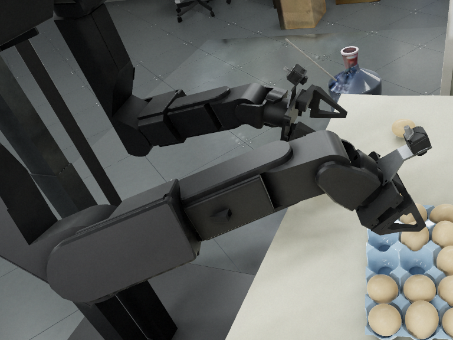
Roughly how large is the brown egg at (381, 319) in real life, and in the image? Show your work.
Actual size ≈ 4.2 cm
Endpoints: (368, 319), (401, 319)
Size in pixels = 401 − 368 = 33 px
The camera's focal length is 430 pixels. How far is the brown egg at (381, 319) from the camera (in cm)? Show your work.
Depth = focal length × actual size ÷ size in pixels = 430 × 4.2 ÷ 33 = 54.7 cm
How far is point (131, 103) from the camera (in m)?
0.96
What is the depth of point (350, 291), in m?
0.65
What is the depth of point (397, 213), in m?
0.55
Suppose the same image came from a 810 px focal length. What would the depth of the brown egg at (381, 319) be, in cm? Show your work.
Depth = focal length × actual size ÷ size in pixels = 810 × 4.2 ÷ 33 = 103.1 cm
